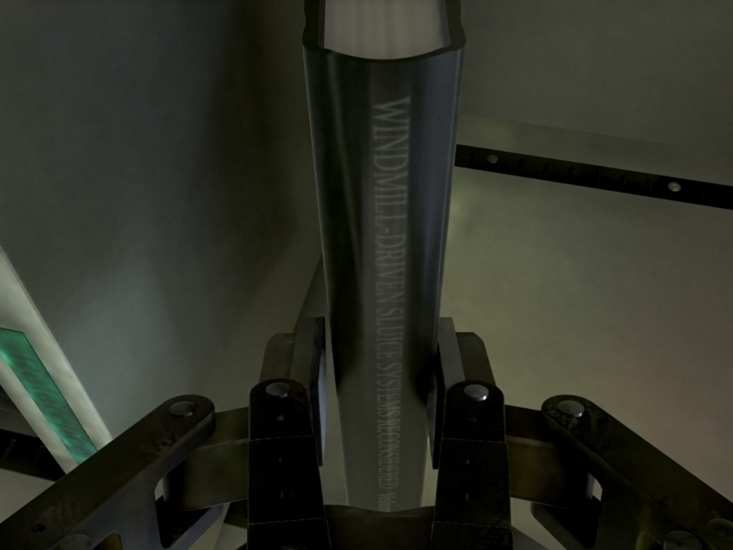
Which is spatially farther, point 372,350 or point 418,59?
point 372,350

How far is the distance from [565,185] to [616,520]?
326mm

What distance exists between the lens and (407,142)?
127 millimetres

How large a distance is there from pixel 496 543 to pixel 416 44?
7.5 centimetres

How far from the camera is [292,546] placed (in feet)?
0.374

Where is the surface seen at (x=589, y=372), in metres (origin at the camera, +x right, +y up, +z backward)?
(0.104, -0.045, -0.374)

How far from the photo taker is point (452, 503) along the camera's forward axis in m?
0.127

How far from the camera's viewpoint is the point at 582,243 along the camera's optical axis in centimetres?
42.2

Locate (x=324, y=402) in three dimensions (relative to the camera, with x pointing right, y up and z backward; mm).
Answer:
(-10, -31, -197)

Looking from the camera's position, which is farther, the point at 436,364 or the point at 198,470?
the point at 436,364

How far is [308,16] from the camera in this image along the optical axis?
4.78 inches

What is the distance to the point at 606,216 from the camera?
1.423ft

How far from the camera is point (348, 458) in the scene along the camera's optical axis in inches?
8.83

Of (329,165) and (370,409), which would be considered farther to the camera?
(370,409)

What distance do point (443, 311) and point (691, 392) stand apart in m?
0.120

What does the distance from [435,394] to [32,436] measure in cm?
24.9

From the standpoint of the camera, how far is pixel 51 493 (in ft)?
0.444

